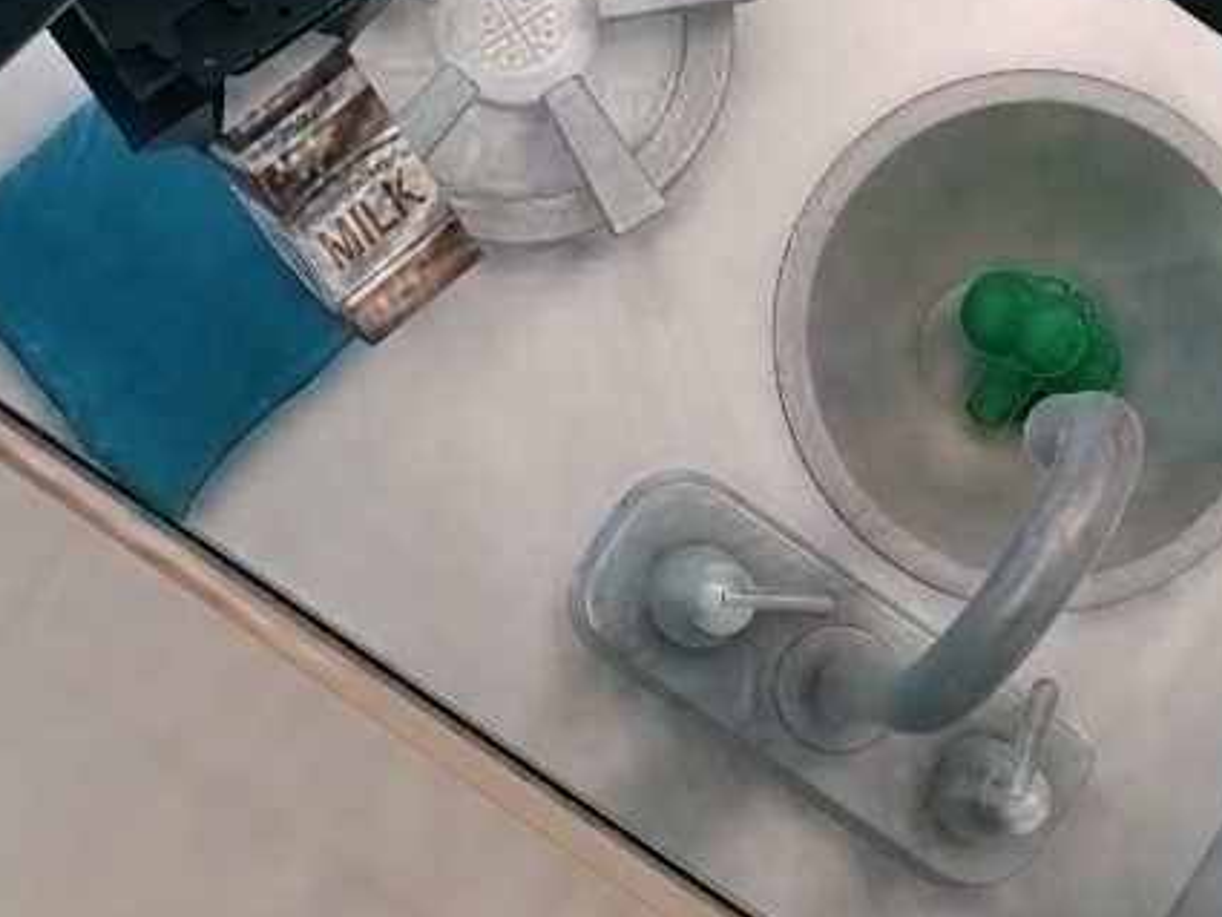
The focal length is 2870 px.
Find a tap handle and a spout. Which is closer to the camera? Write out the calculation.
Tap handle: at (967, 800), depth ≈ 78.3 cm
Spout: at (1036, 567), depth ≈ 66.7 cm
Comparison: 66.7 < 78.3
Answer: spout
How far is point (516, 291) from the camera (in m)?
0.82
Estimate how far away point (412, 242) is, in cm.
72.8
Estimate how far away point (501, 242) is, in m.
0.81
